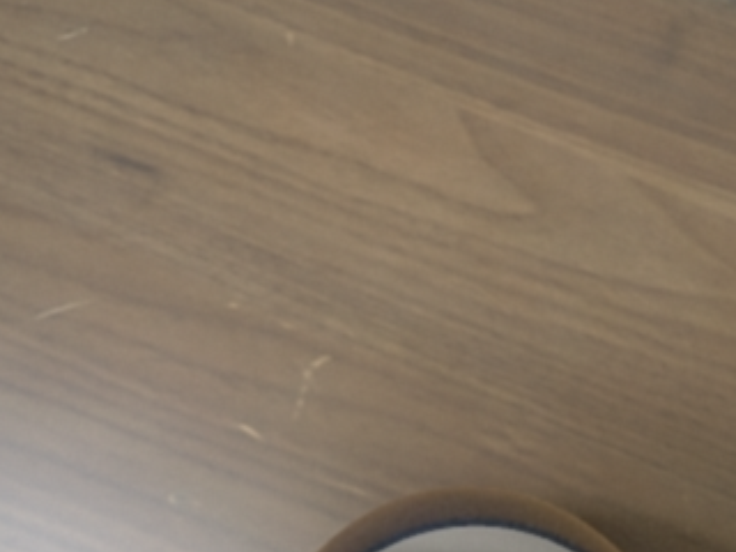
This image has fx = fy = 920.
1. depth of pixel (x=647, y=173)
Measure in m. Leave out the unit.
0.27
2. Pixel (x=677, y=440) closer than 0.11 metres to the lens?
no
3. Would you say pixel (x=734, y=194) sits under 0.4 metres away from the camera?
yes
4. Find the depth of pixel (x=652, y=219). Measure in m. Leave out the unit.
0.26
5. Please estimate how far pixel (x=362, y=10) lies from pixel (x=652, y=219). Measure in m. Leave out the unit.
0.11
6. Pixel (x=716, y=104) is how far from the camera? Measure in m. Leave out the unit.
0.27
